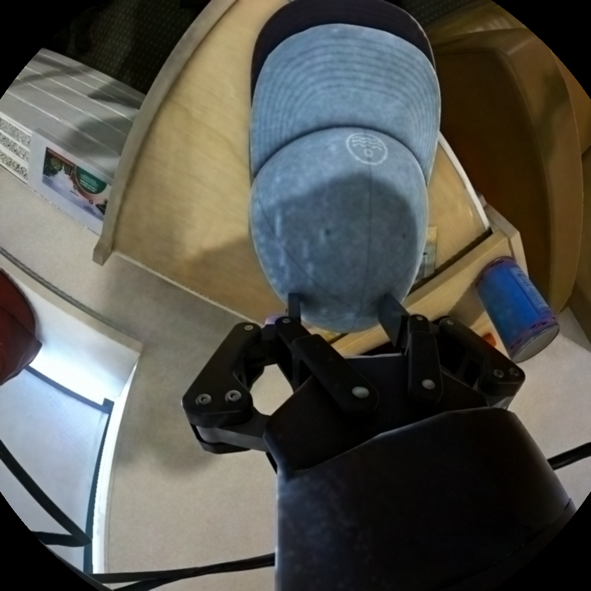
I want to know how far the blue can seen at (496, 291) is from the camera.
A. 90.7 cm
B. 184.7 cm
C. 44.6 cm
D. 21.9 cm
D
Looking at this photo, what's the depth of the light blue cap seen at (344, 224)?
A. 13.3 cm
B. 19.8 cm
A
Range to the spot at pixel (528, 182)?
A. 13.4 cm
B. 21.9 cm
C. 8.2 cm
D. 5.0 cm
B
